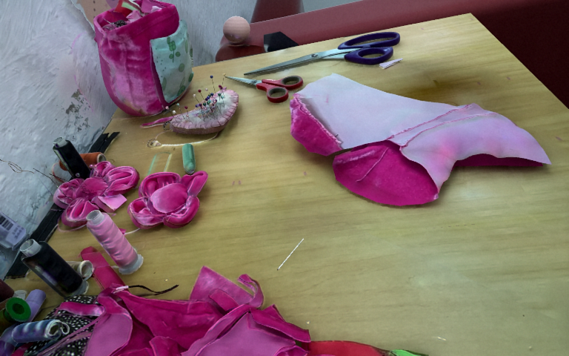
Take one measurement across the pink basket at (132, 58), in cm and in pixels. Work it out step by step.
Real size ≈ 12.6 cm
Opposite edges: (100, 67), (191, 47)
Size in the image = √((191 - 100)² + (67 - 47)²) = 93 px
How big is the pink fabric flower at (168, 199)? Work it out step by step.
Real size ≈ 6.5 cm
Opposite edges: (133, 200), (198, 199)
Size in the image = √((198 - 133)² + (200 - 199)²) = 65 px
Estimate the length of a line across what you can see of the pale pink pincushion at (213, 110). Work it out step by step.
Real size ≈ 8.8 cm
Opposite edges: (180, 132), (238, 95)
Size in the image = √((238 - 180)² + (132 - 95)²) = 69 px
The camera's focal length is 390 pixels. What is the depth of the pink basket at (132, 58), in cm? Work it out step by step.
Distance = focal length · real size / size in the image = 390 · 12.6 / 93 = 52.8 cm
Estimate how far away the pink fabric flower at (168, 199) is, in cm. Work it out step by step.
Distance = focal length · real size / size in the image = 390 · 6.5 / 65 = 39.0 cm
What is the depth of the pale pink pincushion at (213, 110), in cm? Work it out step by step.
Distance = focal length · real size / size in the image = 390 · 8.8 / 69 = 49.7 cm
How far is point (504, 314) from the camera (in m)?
0.25
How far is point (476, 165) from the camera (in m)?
0.35
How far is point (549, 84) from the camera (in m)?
0.95
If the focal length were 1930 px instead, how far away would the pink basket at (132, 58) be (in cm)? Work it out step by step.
Distance = focal length · real size / size in the image = 1930 · 12.6 / 93 = 261.5 cm
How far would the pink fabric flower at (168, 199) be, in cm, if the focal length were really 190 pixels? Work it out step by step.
Distance = focal length · real size / size in the image = 190 · 6.5 / 65 = 19.0 cm
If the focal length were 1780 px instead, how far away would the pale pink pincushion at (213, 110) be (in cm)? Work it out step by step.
Distance = focal length · real size / size in the image = 1780 · 8.8 / 69 = 227.0 cm
